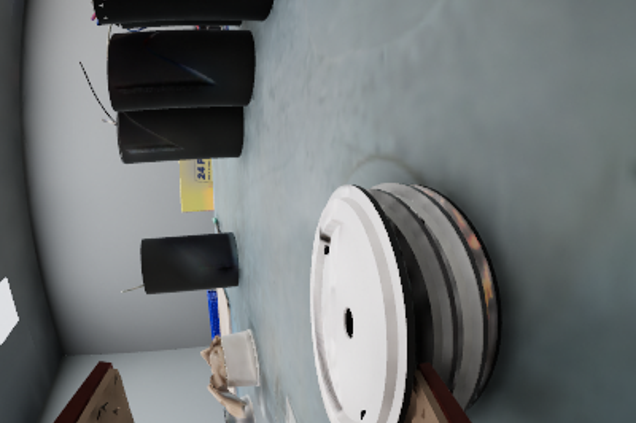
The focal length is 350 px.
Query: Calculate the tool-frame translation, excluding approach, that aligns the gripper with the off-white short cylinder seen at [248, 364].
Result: left by 2.9 cm, down by 23.8 cm
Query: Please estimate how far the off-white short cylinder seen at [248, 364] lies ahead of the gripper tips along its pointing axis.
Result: 31.9 cm
